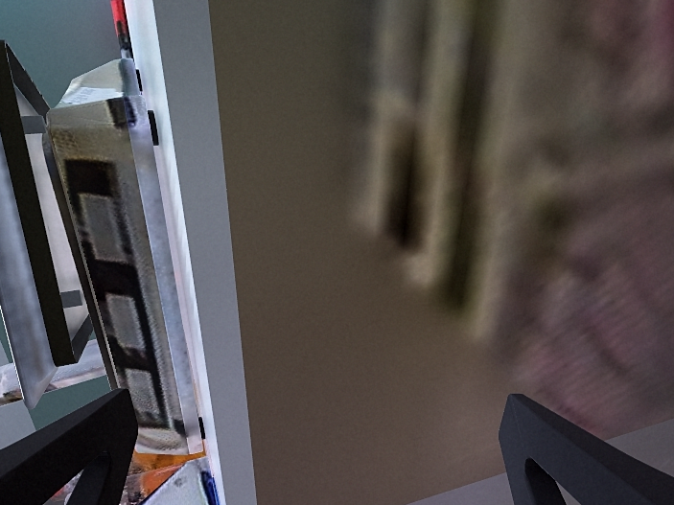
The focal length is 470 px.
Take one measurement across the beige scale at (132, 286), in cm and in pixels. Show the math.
Real size ≈ 41.4 cm
Opposite edges: (89, 71), (149, 453)
Apparent size = √((149 - 89)² + (453 - 71)²) = 387 px
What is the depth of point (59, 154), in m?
0.340
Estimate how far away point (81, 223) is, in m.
0.368
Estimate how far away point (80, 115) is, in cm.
33.6
